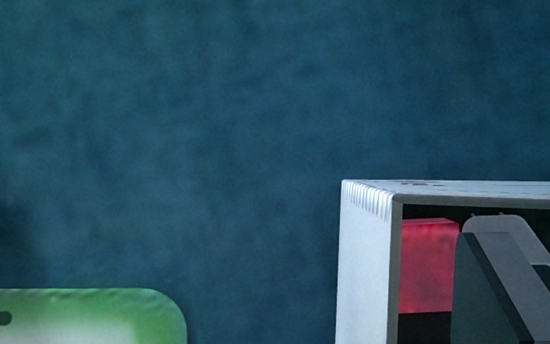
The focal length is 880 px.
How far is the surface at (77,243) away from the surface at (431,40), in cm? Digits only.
18.5
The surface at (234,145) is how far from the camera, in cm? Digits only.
39.9
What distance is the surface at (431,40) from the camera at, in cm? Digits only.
39.7
